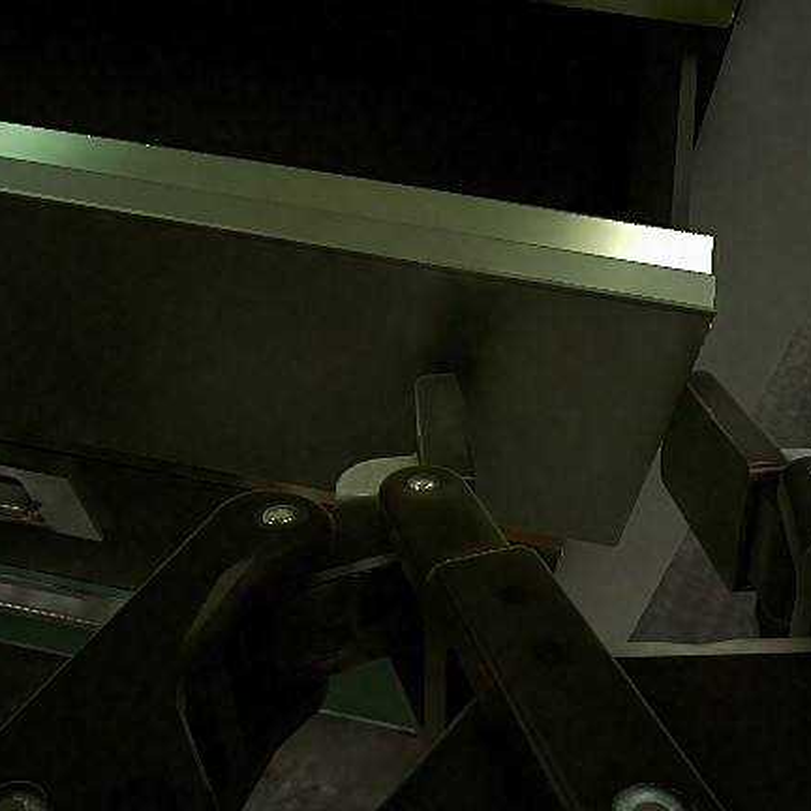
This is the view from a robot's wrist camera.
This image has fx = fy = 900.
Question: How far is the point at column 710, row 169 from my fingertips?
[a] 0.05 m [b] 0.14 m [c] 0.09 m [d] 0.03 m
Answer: [c]

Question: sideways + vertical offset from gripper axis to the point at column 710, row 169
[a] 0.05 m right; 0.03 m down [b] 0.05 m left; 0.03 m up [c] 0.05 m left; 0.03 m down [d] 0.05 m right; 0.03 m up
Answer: [d]

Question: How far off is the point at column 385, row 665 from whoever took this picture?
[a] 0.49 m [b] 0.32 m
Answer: [a]

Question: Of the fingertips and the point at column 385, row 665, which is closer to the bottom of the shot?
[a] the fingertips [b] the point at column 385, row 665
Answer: [b]

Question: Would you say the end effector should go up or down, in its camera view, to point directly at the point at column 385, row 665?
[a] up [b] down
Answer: [b]

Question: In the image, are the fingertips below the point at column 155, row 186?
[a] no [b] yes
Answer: [b]

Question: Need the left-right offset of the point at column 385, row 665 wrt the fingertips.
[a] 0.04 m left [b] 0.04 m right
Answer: [a]

